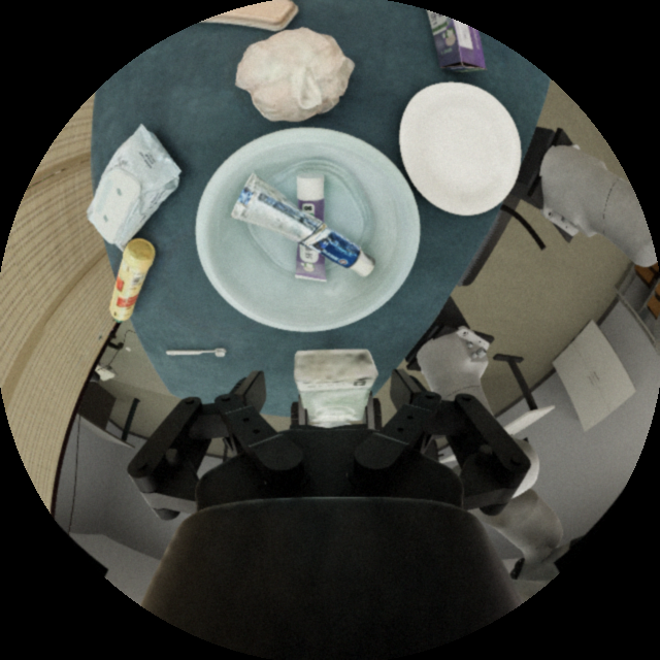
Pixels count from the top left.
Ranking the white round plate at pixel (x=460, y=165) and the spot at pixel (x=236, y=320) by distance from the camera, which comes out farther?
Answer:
the spot at pixel (x=236, y=320)
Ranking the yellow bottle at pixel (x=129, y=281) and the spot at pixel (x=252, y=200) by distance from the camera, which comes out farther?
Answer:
the yellow bottle at pixel (x=129, y=281)
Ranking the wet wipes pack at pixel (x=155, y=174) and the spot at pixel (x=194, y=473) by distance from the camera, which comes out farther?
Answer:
the wet wipes pack at pixel (x=155, y=174)
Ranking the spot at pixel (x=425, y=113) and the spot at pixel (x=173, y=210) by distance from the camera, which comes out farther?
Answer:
the spot at pixel (x=173, y=210)
